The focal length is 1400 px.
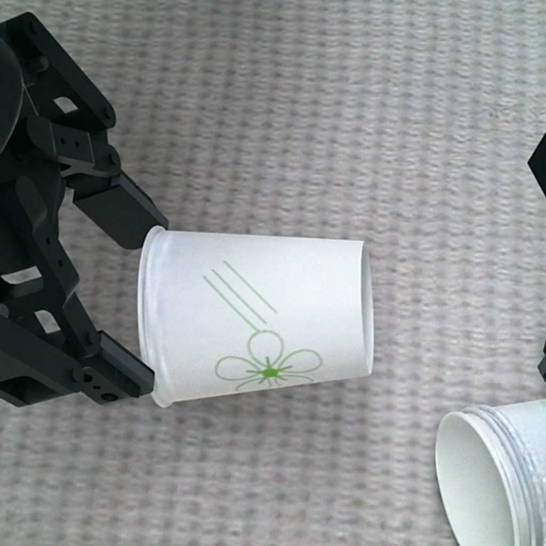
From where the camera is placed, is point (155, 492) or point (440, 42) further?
point (440, 42)

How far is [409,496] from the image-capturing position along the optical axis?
23.52 inches

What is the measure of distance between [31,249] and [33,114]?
0.06 meters

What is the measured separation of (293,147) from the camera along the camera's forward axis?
692 mm

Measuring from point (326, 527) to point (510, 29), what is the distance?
292 millimetres

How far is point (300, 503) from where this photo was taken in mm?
596

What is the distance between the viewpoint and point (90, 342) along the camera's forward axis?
484 mm

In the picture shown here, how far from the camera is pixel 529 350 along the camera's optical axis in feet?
2.08

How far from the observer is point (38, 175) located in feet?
1.59

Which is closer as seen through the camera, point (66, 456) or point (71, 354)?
point (71, 354)

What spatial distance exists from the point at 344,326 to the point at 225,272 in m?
0.05

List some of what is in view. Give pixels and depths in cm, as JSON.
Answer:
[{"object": "cup", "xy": [499, 431], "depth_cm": 53.6}]

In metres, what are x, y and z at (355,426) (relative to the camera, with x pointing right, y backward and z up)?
(0.036, -0.614, -0.067)

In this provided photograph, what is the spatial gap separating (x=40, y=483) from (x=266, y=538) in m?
0.10

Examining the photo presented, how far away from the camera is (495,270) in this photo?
2.150 ft

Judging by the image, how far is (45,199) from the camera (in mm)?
486

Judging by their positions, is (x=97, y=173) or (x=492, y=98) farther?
(x=492, y=98)

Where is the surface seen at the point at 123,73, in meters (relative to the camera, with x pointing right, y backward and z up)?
(-0.077, -0.717, 0.102)
